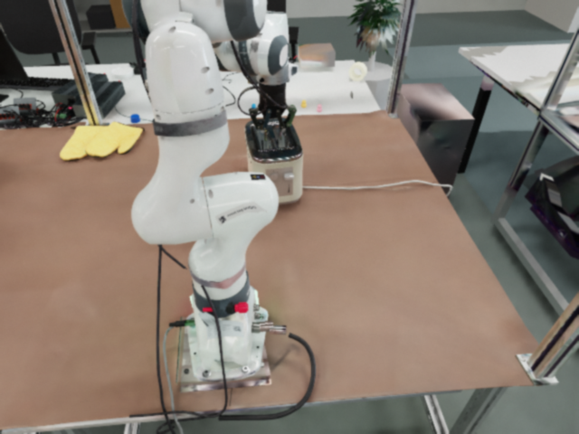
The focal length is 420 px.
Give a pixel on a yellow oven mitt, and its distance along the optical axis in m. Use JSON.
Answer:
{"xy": [111, 140], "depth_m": 1.553}

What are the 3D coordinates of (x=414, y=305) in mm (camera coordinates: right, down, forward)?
(307, 216, 1017)

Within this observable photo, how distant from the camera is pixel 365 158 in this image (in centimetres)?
150.5

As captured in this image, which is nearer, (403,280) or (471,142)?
(403,280)

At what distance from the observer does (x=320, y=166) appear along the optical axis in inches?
57.73

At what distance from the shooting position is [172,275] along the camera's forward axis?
109.0 cm

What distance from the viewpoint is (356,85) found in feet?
6.582

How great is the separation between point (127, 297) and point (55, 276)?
21.8 centimetres

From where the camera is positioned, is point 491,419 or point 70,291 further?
point 491,419

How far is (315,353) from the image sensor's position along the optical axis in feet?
3.017

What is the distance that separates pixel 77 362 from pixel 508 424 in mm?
1479

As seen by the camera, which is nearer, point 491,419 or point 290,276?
point 290,276

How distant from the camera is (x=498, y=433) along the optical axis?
150.0 cm

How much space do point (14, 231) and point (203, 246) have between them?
76.3 cm

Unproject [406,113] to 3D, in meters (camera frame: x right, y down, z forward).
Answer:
(0.604, -0.534, 2.143)

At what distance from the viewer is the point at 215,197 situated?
27.35 inches

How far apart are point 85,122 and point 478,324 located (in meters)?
1.574

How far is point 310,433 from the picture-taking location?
4.924 ft
